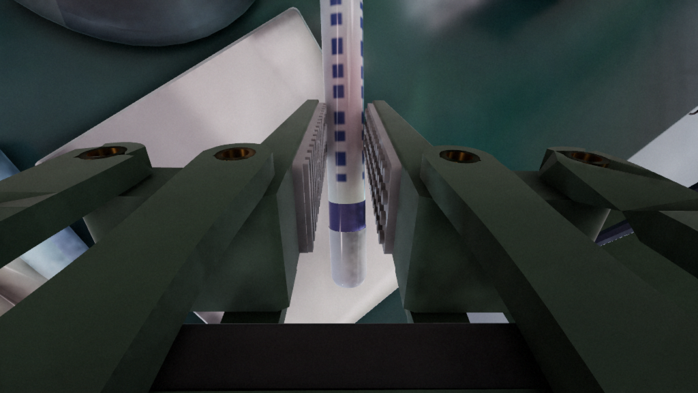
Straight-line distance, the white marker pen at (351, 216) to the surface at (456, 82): 12 cm.
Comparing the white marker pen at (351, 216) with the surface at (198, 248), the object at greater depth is the white marker pen at (351, 216).
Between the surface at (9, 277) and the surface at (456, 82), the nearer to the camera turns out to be the surface at (9, 277).
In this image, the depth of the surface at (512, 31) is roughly 19 cm.
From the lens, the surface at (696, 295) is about 26 cm away.
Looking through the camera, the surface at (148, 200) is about 3 cm away.
